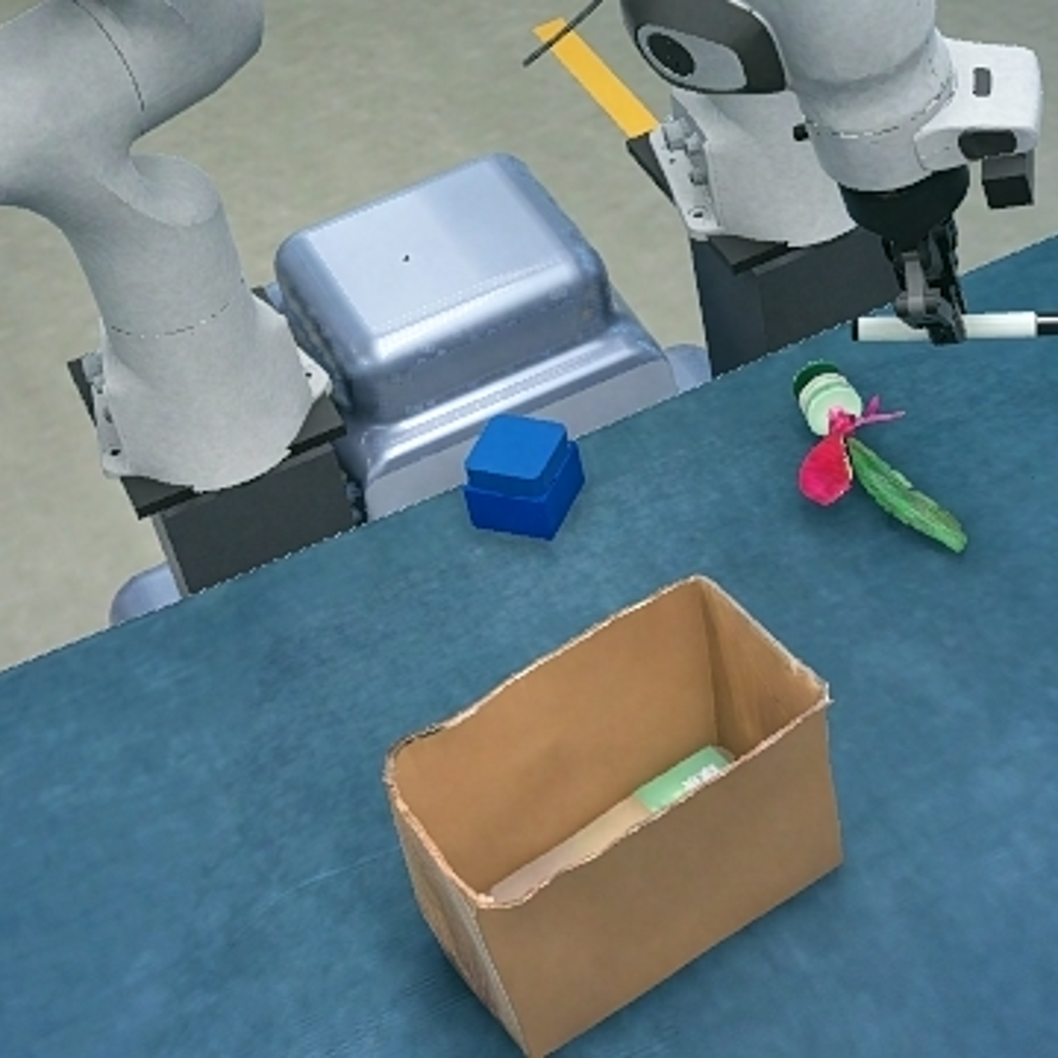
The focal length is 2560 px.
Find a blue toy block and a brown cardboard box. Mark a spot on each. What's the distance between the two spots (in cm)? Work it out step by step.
Blue toy block: at (509, 451), depth ≈ 181.3 cm
Brown cardboard box: at (518, 794), depth ≈ 155.8 cm
Gap in the image plane ≈ 21.7 cm
Depth gap = 181.3 - 155.8 = 25.5 cm
Total distance = √(gap in the image plane² + depth gap²) = √(21.7² + 25.5²) = 33.5 cm
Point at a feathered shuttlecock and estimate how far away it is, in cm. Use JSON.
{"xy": [827, 398], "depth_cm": 182.9}
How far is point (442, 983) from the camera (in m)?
1.56
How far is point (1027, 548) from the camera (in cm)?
173.7
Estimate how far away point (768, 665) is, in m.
1.52
